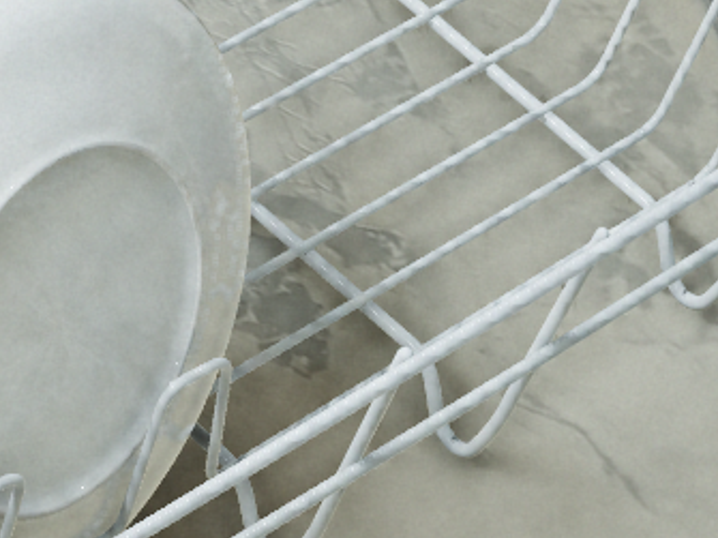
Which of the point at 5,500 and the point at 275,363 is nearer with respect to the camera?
the point at 5,500

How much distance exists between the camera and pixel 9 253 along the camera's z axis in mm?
1770

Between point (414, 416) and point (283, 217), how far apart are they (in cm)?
8.6

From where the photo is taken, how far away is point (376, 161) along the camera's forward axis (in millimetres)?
2019

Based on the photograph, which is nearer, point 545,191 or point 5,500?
point 5,500

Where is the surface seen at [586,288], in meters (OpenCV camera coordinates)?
(0.070, 0.006, 2.001)

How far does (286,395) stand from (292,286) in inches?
1.82

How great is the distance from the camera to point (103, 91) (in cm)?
178.2

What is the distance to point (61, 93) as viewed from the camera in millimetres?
1770

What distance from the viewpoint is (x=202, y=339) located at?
184.9cm

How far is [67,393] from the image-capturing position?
1.808 meters

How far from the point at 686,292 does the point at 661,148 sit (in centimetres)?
6.7

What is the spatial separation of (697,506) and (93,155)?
26.0cm

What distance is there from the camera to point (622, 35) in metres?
2.020

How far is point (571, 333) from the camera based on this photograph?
189.3 centimetres

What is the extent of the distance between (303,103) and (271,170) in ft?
0.110

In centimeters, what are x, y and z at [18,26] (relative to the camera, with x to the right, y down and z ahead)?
(-9.3, -6.6, 176.0)

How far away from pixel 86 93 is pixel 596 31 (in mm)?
344

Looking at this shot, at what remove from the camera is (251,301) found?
1965 mm

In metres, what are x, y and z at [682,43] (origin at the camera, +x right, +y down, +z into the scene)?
(0.105, -0.073, 2.089)
